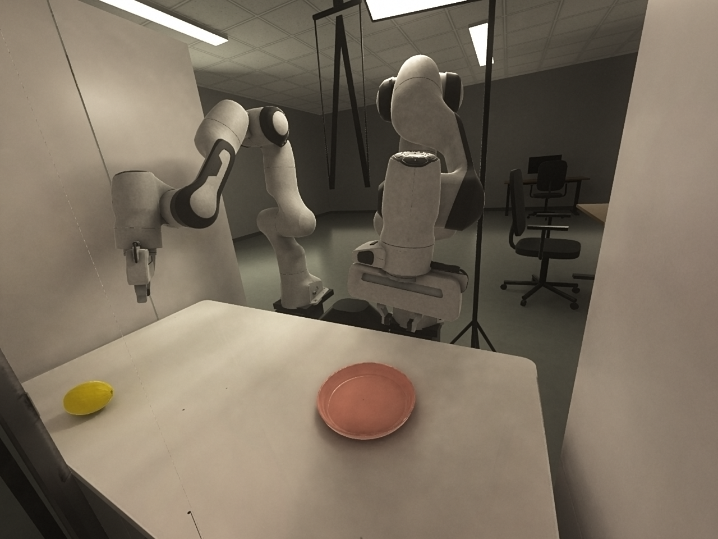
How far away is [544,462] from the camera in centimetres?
43.9

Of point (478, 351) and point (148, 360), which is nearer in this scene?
point (478, 351)

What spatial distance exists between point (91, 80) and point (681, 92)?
4.090 ft

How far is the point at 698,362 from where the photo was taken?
20.6 centimetres

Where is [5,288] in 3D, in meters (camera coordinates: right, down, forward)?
(-0.872, 0.046, 0.705)

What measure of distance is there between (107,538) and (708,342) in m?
0.928

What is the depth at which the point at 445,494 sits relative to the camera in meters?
0.407

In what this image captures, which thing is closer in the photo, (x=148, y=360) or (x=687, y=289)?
(x=687, y=289)

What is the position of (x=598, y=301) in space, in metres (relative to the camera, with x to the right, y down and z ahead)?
(0.300, 0.040, 0.358)

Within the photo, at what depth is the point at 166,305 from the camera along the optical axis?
3.437ft

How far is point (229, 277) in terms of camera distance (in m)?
1.305

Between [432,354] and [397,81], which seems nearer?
[397,81]

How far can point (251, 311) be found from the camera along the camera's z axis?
103.6 cm

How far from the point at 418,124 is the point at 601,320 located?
0.456 metres

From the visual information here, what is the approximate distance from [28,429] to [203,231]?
33.26 inches

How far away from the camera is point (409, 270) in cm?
44.1

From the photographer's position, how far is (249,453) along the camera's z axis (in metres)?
0.494
